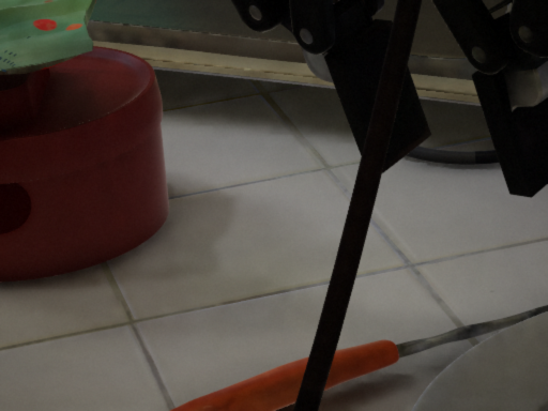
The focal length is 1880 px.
The segment joining the fish slice at column 353, row 363 and point column 128, row 193 has a length of 16.2 cm.
The estimated distance from point column 274, row 209 to point column 171, row 169 is 7.2 cm.
The depth of point column 274, row 209 is 79.3 cm.
